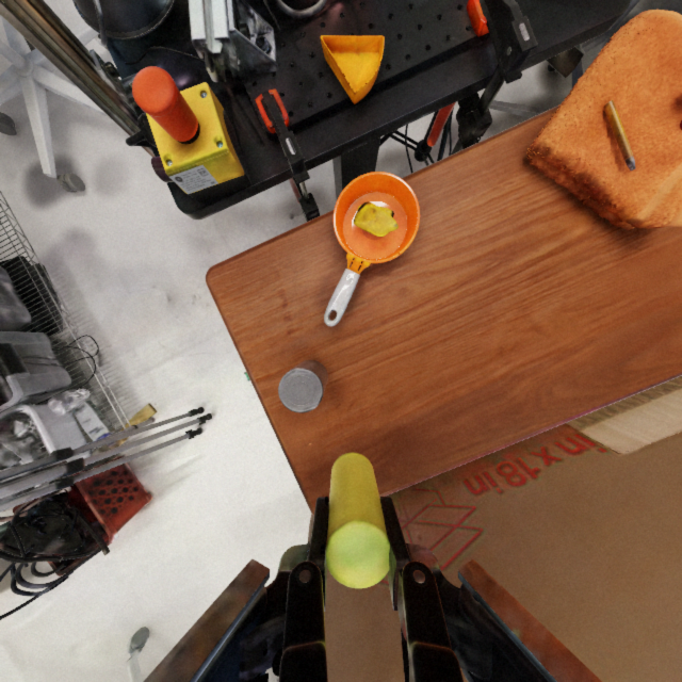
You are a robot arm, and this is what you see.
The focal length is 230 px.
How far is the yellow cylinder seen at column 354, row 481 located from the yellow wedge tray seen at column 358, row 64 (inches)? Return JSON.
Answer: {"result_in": 16.6}
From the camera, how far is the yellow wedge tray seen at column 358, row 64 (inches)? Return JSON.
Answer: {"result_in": 10.3}
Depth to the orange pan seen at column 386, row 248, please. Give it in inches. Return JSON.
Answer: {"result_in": 10.3}
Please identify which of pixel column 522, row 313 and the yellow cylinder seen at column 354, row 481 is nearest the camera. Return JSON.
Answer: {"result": "yellow cylinder seen at column 354, row 481"}
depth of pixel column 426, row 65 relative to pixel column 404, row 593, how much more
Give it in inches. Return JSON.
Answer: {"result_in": 7.7}
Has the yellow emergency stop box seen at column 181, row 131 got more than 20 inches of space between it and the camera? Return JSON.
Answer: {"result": false}
